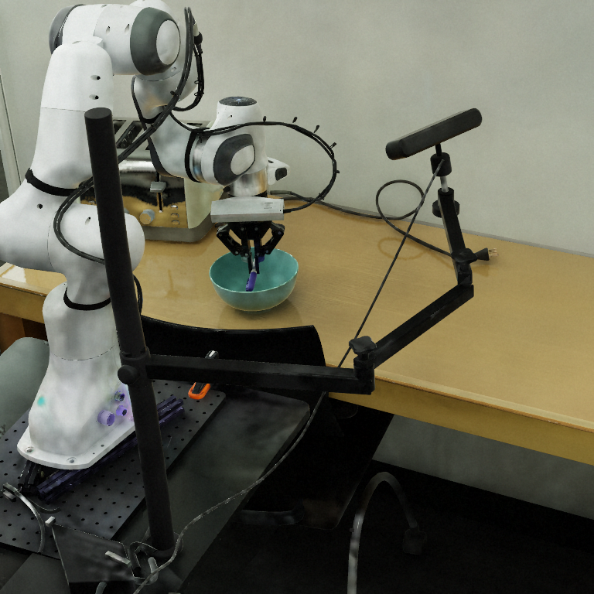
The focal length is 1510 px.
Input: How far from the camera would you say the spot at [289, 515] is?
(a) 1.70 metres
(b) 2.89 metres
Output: (b) 2.89 metres
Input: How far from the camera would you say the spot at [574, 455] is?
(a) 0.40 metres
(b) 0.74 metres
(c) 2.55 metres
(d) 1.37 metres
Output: (c) 2.55 metres
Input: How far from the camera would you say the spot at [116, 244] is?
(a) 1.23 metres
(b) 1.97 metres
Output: (b) 1.97 metres
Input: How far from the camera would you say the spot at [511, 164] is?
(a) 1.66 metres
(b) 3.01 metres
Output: (b) 3.01 metres
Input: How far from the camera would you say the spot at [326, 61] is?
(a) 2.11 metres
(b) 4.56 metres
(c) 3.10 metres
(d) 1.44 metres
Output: (c) 3.10 metres
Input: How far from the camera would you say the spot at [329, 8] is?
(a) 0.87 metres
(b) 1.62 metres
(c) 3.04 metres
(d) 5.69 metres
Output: (c) 3.04 metres
